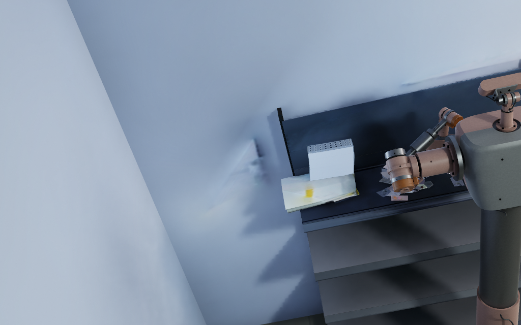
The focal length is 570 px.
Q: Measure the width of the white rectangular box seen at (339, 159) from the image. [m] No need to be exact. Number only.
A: 0.2
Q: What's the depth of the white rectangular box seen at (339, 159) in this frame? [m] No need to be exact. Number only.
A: 2.7
